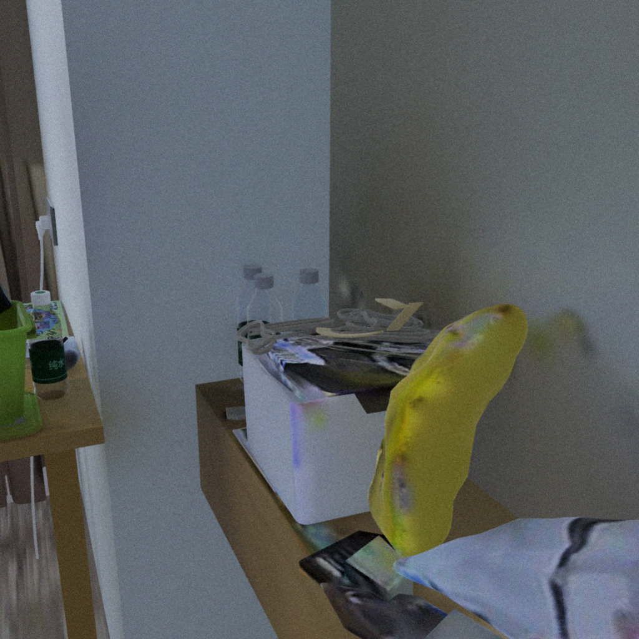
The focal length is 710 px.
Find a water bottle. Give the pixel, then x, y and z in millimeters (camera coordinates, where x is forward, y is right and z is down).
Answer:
(40, 354), at (1181, -465, 59)

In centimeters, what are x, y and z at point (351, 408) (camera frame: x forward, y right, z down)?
(78.4, 3.6, 9.8)

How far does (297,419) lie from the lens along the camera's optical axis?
2.484ft

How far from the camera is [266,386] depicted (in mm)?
837

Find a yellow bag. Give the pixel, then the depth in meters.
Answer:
[454,390], 0.653 meters

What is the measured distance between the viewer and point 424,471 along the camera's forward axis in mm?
662

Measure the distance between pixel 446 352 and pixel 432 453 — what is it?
0.310 ft

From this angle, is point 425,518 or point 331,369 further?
point 331,369

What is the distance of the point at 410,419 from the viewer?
2.137 ft

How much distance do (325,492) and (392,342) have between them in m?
0.228

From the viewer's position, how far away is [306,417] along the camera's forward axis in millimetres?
758

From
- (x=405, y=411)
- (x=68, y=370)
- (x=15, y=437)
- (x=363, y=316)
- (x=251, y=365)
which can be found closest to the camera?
(x=405, y=411)

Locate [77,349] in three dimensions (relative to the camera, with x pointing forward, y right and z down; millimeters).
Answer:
(1366, -467, 57)

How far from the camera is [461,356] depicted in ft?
2.164

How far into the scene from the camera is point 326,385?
795mm

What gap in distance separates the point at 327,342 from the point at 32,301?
0.548 meters

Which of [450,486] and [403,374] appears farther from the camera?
[403,374]

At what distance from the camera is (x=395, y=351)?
2.942 ft

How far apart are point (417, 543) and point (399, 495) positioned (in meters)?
0.050
